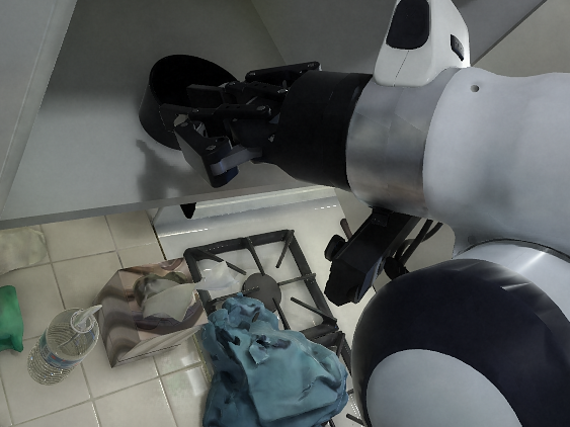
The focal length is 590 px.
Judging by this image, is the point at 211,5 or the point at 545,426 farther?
the point at 211,5

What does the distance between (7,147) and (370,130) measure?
0.195m

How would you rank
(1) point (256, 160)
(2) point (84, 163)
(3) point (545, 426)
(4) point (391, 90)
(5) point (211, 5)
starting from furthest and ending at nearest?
(5) point (211, 5), (2) point (84, 163), (1) point (256, 160), (4) point (391, 90), (3) point (545, 426)

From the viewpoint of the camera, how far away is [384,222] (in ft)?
1.148

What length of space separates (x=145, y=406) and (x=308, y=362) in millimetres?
266

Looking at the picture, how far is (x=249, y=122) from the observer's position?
38.9cm

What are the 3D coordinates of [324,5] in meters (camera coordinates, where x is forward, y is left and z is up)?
(0.623, -0.042, 0.221)

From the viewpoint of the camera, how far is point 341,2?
60.5cm

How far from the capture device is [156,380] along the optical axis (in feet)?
2.967

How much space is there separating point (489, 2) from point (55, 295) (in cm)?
71.8

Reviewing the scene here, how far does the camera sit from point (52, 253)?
91.3 centimetres

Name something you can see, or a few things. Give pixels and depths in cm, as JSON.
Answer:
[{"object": "blue cloth", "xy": [290, 406], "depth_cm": 92.2}, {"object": "plastic water bottle", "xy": [73, 348], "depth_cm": 70.2}]

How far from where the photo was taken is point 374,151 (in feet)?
1.043

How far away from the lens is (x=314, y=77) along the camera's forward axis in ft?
1.191

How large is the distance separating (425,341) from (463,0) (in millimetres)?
374

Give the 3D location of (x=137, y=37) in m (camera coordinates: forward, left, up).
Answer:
(0.575, 0.148, 0.176)

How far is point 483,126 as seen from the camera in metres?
0.288

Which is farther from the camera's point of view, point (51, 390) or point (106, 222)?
point (106, 222)
